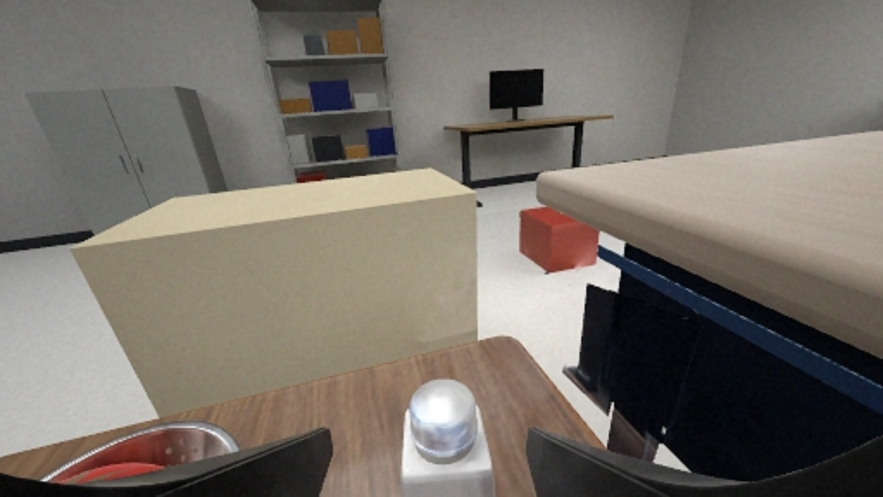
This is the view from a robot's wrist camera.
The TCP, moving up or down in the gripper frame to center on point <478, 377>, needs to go 6.0 centimeters down.
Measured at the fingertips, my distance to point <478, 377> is 11.7 centimeters.
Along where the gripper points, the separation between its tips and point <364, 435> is 5.6 centimeters.
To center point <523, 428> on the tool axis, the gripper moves 5.0 centimeters to the right and 6.0 centimeters down.
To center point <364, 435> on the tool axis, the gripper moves 3.9 centimeters to the left and 6.6 centimeters down.
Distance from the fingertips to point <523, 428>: 9.5 centimeters.
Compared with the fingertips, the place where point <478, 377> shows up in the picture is higher.
